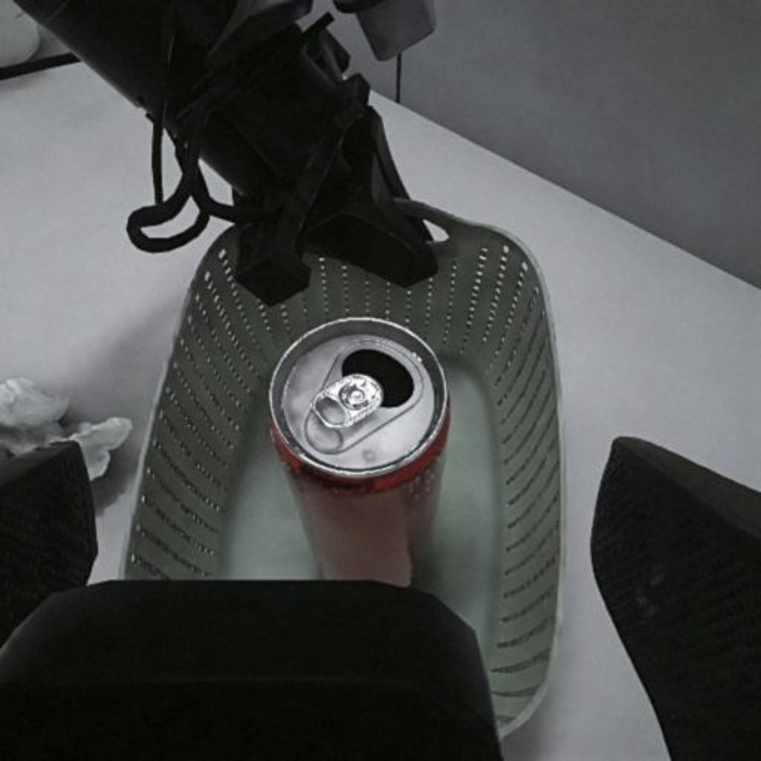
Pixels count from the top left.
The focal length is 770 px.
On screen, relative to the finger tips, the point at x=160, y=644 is lower.
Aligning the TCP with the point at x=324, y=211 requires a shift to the left.
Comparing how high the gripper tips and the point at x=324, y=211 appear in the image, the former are lower.
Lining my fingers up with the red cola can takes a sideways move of 6 mm right.
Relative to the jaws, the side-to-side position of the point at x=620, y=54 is 131 mm right.
